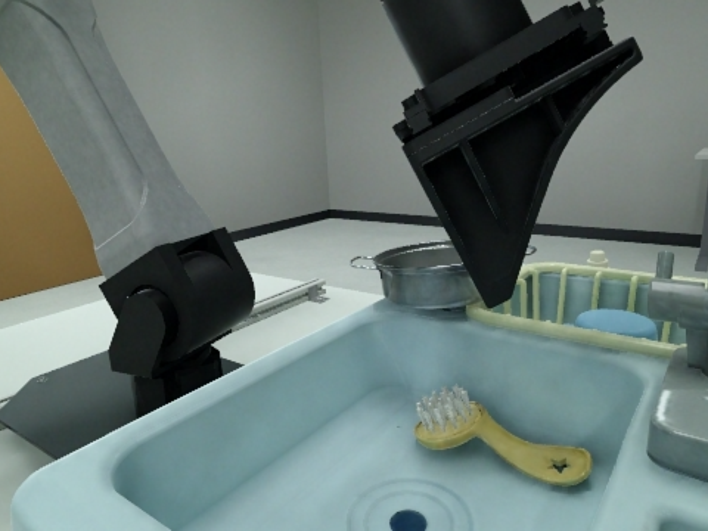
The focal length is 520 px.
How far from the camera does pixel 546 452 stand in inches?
11.02

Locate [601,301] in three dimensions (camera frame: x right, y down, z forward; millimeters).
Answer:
(194, 28, 401)

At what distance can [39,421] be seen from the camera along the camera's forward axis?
1.265 feet

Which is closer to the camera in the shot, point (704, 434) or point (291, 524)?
point (704, 434)

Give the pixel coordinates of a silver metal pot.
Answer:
(440, 288)

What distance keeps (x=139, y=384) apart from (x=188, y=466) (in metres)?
0.136

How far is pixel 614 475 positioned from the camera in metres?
0.181

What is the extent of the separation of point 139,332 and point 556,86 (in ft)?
0.896

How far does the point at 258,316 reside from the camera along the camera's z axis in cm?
62.7

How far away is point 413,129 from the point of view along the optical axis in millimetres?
215

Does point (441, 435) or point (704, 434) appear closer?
point (704, 434)

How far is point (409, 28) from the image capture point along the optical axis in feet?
0.769

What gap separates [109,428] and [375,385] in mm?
189

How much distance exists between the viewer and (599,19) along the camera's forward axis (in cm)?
20.3

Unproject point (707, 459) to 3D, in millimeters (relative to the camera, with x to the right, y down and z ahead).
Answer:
(118, 65, 170)

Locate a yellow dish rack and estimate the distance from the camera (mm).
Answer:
[652,347], 262 mm

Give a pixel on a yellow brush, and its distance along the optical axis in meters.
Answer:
(455, 429), 0.286 meters

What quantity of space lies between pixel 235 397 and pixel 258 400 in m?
0.016

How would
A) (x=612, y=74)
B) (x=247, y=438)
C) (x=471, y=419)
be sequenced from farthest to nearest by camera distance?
(x=471, y=419), (x=247, y=438), (x=612, y=74)

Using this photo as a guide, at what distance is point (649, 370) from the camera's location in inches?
9.86
